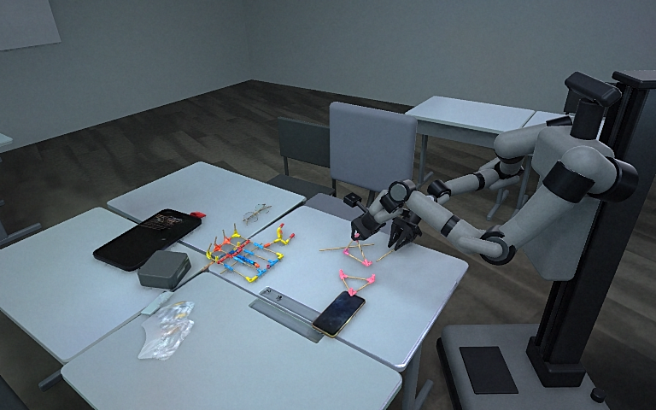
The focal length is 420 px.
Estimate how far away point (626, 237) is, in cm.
115.5
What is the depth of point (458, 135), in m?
2.588
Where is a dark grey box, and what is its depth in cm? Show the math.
Location: (156, 271)
Edges: (141, 267), (187, 272)
Span in pixels = √((187 - 141)² + (272 - 267)²) = 46 px
Physical span ≈ 13.7 cm
Depth = focal length · physical span / span in pixels = 420 · 13.7 / 46 = 125.1 cm
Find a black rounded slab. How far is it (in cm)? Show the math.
Location: (114, 254)
Edges: (109, 263), (190, 215)
Span in pixels = √((190 - 109)² + (263 - 215)²) = 94 px
Physical span ≈ 34.6 cm
Depth = focal length · physical span / span in pixels = 420 · 34.6 / 94 = 154.6 cm
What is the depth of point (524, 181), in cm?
265.1
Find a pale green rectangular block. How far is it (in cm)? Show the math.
Location: (155, 307)
Edges: (144, 315), (170, 291)
Span in pixels = √((170 - 144)² + (315 - 291)²) = 35 px
Physical span ≈ 10.0 cm
Depth = focal length · physical span / span in pixels = 420 · 10.0 / 35 = 120.0 cm
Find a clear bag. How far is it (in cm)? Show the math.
Location: (171, 334)
Edges: (143, 327), (190, 332)
Span in pixels = √((190 - 143)² + (332 - 327)²) = 47 px
Physical span ≈ 13.0 cm
Depth = focal length · physical span / span in pixels = 420 · 13.0 / 47 = 116.2 cm
